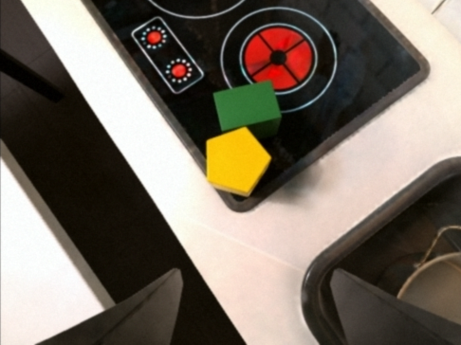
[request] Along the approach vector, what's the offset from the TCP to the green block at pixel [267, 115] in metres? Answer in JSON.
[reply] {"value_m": 0.08}
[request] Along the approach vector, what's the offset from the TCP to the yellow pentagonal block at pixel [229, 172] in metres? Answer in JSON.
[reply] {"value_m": 0.06}
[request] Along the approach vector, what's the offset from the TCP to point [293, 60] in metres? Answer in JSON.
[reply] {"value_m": 0.15}
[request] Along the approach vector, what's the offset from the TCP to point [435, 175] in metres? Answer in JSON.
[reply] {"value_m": 0.09}
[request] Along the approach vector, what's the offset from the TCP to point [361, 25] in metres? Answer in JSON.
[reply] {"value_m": 0.18}
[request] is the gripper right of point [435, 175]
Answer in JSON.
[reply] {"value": false}
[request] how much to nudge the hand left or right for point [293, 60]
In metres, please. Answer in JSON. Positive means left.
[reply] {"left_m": -0.03}
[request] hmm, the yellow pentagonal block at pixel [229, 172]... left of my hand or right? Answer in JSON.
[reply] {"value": "left"}
